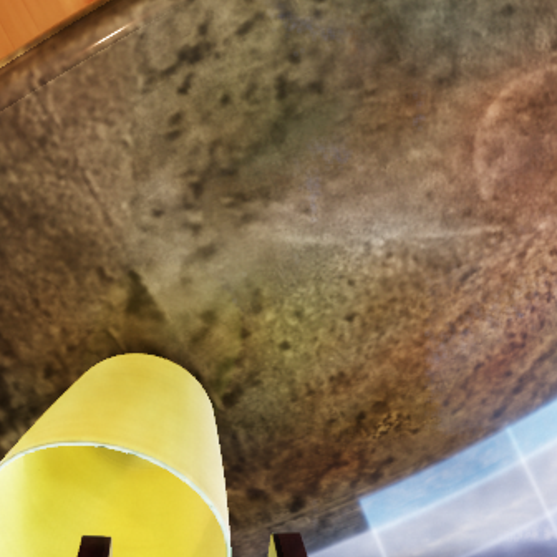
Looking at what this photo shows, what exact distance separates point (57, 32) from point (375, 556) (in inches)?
10.26

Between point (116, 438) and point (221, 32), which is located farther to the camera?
point (221, 32)

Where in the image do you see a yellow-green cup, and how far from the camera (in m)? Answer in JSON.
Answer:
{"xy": [140, 420], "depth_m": 0.181}

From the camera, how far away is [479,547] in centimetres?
28.6

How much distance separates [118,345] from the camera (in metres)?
0.246

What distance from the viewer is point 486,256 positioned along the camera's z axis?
0.243 meters

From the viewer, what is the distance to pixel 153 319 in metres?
0.244

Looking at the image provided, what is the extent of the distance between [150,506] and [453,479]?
0.128m

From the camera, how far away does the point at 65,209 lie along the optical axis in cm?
22.9

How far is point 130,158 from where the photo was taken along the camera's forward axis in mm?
225

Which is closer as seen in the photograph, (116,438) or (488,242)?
(116,438)

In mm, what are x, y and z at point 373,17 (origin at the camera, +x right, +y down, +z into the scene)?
(36, -89, 214)

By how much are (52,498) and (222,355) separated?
0.275 feet

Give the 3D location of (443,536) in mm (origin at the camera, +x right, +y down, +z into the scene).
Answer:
(78, 119, 282)

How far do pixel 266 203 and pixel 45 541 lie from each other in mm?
143

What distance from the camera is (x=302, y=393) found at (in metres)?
0.256

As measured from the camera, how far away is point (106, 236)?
233mm

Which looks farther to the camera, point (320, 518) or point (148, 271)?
point (320, 518)
